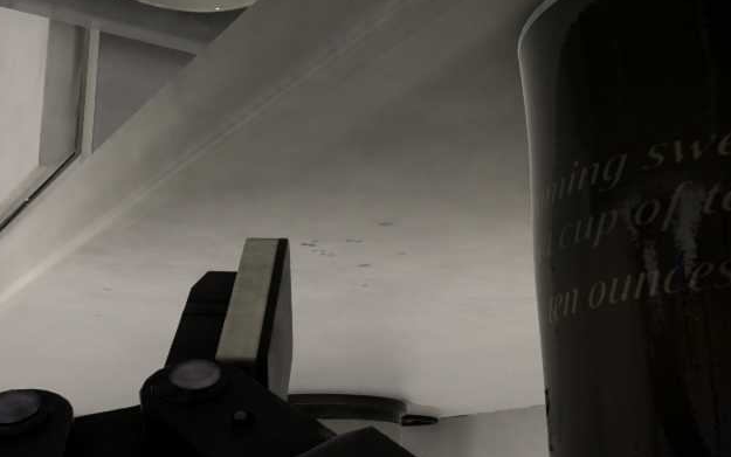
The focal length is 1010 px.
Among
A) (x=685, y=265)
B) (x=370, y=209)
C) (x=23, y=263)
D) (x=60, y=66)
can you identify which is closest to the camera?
(x=685, y=265)

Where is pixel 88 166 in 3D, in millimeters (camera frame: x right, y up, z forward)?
(-111, 25, 403)

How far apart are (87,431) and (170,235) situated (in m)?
0.286

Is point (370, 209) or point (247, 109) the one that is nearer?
point (247, 109)

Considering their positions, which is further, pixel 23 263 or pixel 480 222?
pixel 23 263

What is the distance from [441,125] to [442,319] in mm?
293

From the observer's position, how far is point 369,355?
0.692 m

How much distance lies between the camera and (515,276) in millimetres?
463

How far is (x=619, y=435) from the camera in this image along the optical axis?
179 millimetres

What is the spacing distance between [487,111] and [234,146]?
2.99 inches

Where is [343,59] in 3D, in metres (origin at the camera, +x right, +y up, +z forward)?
(-0.005, 0.041, 0.242)

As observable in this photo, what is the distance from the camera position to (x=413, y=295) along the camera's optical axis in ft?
1.645

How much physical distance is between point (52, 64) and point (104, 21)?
46 millimetres

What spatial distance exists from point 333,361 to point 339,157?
42.7cm

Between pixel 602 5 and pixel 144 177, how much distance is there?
19.1cm

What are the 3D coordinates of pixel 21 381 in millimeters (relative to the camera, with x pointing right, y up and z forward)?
(-281, -125, 819)

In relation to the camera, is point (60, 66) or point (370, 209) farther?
point (60, 66)

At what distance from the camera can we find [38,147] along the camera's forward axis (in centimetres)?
50.8

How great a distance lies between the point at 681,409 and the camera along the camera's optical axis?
171mm

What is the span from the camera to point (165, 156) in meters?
0.328

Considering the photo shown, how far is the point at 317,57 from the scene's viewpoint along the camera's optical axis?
0.809ft

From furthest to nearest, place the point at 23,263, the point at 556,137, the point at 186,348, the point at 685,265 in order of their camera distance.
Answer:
the point at 23,263 → the point at 556,137 → the point at 685,265 → the point at 186,348

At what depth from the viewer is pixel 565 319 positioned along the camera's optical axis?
0.196 m
